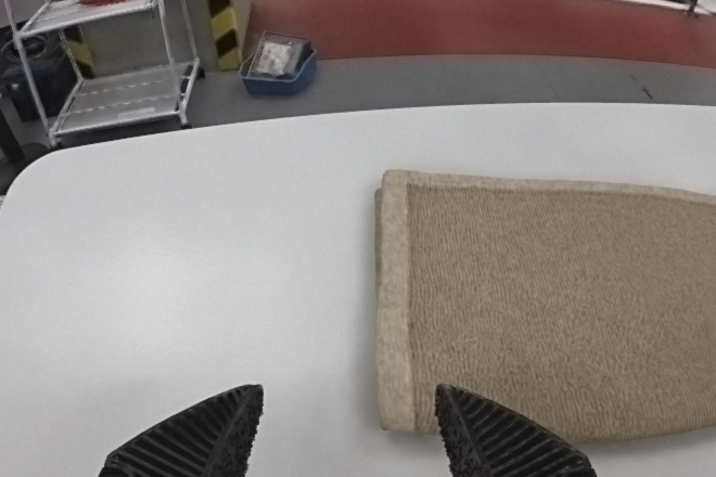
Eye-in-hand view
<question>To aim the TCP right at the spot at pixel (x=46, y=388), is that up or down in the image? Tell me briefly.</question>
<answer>Down, in its own frame.</answer>
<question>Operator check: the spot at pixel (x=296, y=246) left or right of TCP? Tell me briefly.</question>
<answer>Left for the spot at pixel (x=296, y=246).</answer>
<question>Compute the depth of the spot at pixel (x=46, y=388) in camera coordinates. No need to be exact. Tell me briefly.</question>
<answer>22cm.</answer>
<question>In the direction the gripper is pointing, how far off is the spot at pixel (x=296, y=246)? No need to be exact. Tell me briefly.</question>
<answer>Looks like 13cm.</answer>
